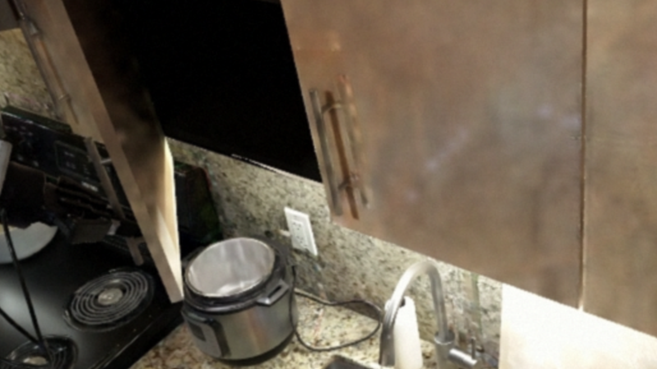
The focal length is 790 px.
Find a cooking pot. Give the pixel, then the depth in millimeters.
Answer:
(238, 272), 1873 millimeters

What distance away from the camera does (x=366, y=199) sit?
1.101 metres

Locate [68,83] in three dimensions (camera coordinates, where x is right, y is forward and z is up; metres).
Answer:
(-0.467, 1.469, 0.182)

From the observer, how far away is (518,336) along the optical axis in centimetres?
145.3

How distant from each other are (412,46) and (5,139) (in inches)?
65.58

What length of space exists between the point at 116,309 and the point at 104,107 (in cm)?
116.3

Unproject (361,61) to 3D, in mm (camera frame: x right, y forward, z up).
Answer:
(40, 955, 148)

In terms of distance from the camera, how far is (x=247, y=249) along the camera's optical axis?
1.831m

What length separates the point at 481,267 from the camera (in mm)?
1023

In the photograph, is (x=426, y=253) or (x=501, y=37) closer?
(x=501, y=37)

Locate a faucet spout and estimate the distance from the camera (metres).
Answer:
(403, 282), 1.394 metres

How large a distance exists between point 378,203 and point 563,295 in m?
0.280

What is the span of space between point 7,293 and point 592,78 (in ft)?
5.656

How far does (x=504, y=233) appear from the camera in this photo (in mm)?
959

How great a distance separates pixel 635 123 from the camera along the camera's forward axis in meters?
0.754

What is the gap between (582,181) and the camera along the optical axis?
0.843 m

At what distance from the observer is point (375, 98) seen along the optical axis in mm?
975

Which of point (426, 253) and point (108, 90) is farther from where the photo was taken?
point (426, 253)
